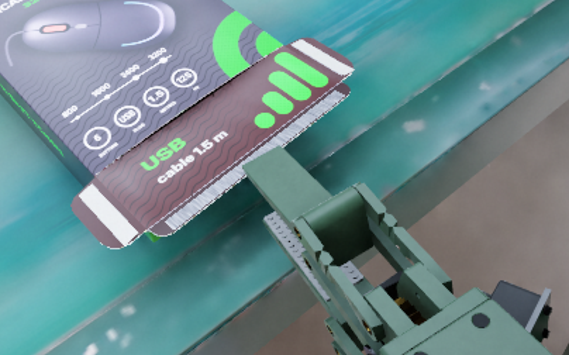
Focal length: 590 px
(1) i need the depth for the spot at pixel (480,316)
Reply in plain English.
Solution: That's 0.192 meters.
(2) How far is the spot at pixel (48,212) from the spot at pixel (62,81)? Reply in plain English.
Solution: It's about 0.089 meters.
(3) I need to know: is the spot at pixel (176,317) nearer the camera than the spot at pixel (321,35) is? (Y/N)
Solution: Y
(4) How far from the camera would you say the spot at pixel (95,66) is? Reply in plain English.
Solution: Roughly 0.385 meters from the viewpoint.
